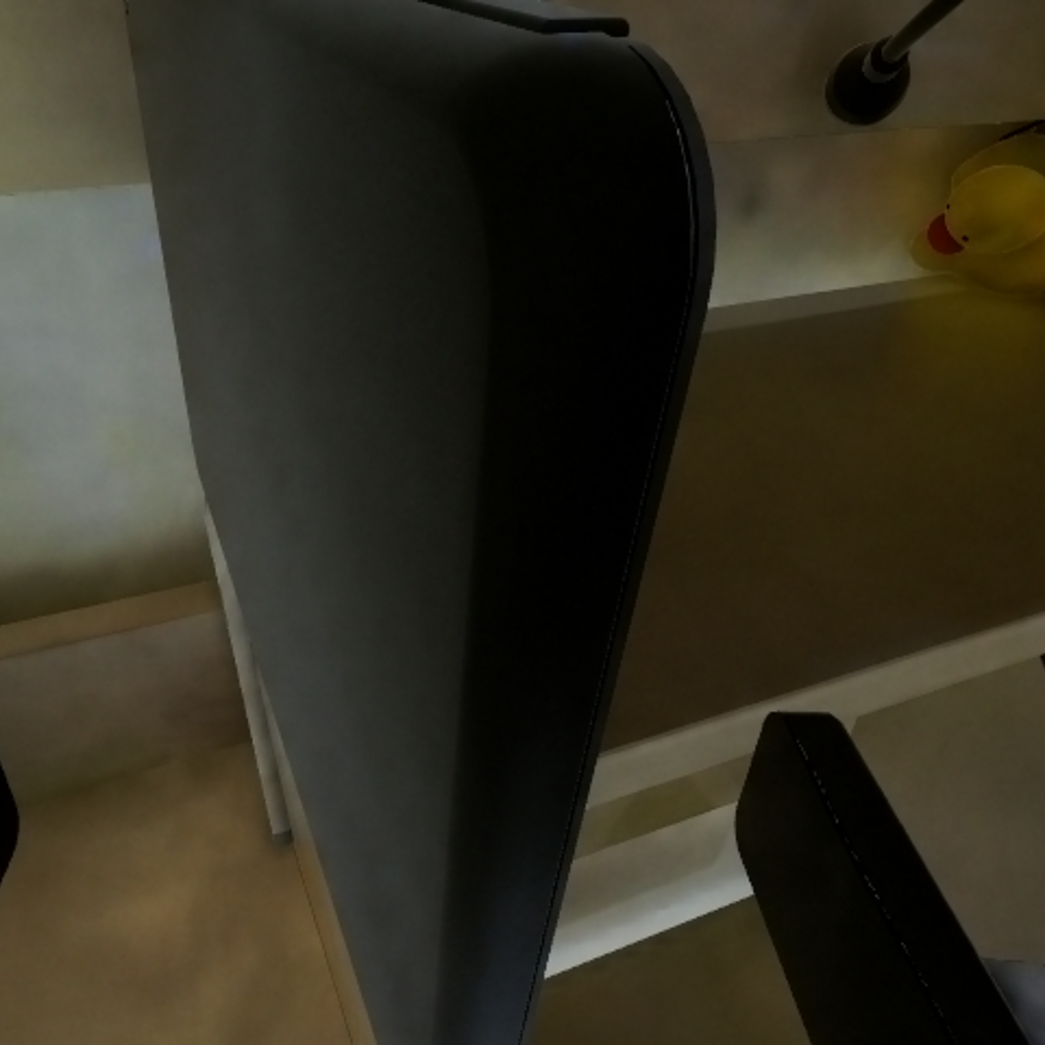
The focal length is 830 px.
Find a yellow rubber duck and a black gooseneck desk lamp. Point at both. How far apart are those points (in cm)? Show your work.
Yellow rubber duck: pixel (1002, 229), depth ≈ 41.9 cm
Black gooseneck desk lamp: pixel (884, 79), depth ≈ 31.7 cm
Difference across the image ≈ 12.0 cm
Depth difference = 41.9 - 31.7 = 10.2 cm
Distance = sqrt(difference across the image^2 + depth difference^2) = sqrt(12.0^2 + 10.2^2) = 15.7 cm
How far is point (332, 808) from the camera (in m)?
0.15
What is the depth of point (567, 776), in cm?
7.4
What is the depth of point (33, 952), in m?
0.35
